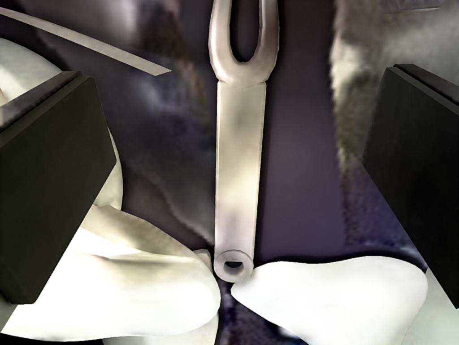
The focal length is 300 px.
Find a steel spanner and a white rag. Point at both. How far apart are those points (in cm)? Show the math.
Steel spanner: at (234, 132), depth ≈ 12.6 cm
White rag: at (348, 307), depth ≈ 15.3 cm
Offset in the image plane ≈ 10.3 cm
Depth offset = 15.3 − 12.6 = 2.7 cm
Total distance = √(offset in the image plane² + depth offset²) = √(10.3² + 2.7²) = 10.6 cm
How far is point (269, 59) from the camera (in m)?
0.116
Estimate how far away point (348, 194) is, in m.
0.142
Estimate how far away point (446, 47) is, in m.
0.118
